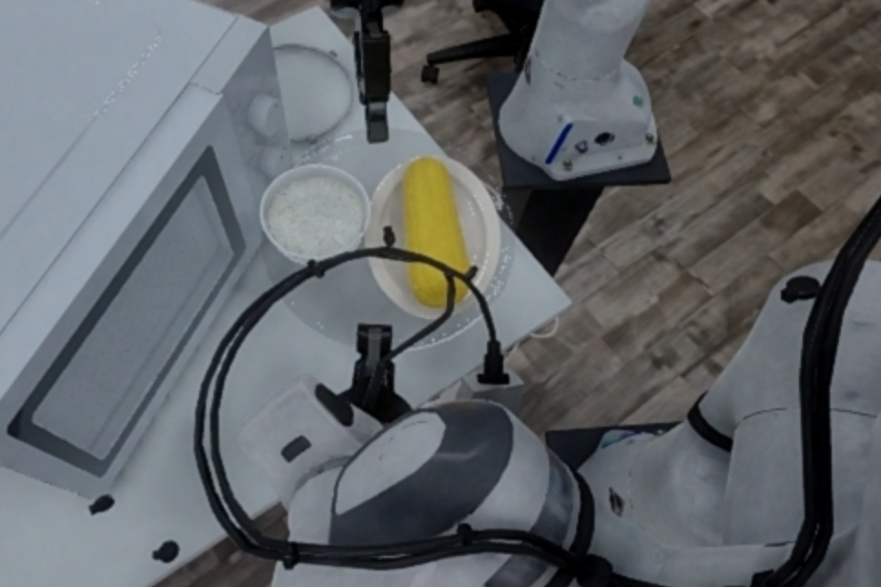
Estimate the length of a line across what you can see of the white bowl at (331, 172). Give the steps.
Actual span ≈ 10.0 cm
Opposite edges: (263, 227), (368, 196)
Span in pixels = √((368 − 263)² + (227 − 196)²) = 109 px
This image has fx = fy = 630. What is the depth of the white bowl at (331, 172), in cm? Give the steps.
Distance from the camera = focal length × actual span / span in pixels = 630 × 10.0 / 109 = 57.8 cm
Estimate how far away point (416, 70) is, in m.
1.93
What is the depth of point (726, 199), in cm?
180.7
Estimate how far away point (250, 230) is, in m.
0.74
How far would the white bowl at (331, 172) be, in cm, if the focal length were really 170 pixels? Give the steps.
Distance from the camera = focal length × actual span / span in pixels = 170 × 10.0 / 109 = 15.6 cm
